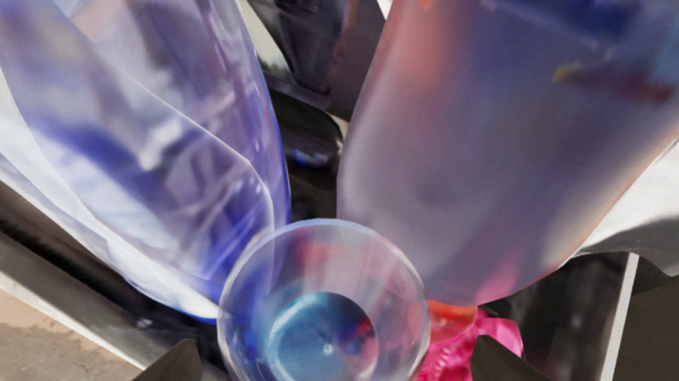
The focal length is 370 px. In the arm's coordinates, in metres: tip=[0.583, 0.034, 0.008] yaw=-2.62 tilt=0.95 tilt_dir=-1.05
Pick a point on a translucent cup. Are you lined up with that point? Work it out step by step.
Translucent cup: pixel (300, 292)
Where the gripper would land if it went straight down: (333, 366)
Error right in the picture ≈ -0.017 m
Error up in the picture ≈ 0.035 m
Picture right, in the arm's axes = (cos(yaw), sin(yaw)) = (cos(-2.62), sin(-2.62)) = (-0.867, -0.498)
Picture up, in the arm's axes = (-sin(yaw), cos(yaw)) = (0.498, -0.867)
Move = error right × picture right + error up × picture up = -0.017 × (-0.867, -0.498) + 0.035 × (0.498, -0.867) = (0.032, -0.022) m
Goal = tip + move = (0.583, 0.034) + (0.032, -0.022) = (0.615, 0.012) m
Distance to move = √(0.032² + (-0.022)²) = 0.039 m
Lined up (within 0.02 m)? 0.039 ≥ 0.02, so no
